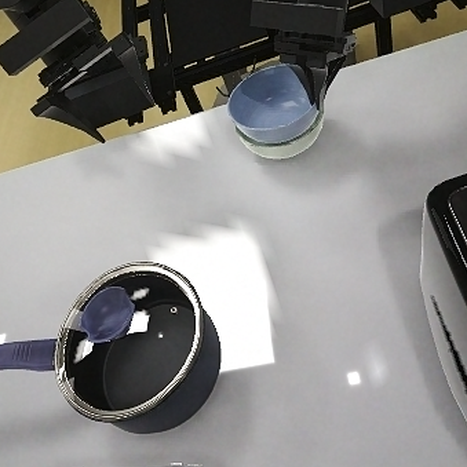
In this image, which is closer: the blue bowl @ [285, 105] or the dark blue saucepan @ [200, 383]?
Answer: The dark blue saucepan
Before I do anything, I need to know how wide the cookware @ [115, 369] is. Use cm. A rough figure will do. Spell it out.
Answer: Sixteen centimetres
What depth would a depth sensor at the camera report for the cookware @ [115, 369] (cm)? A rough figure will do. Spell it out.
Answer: Forty-eight centimetres
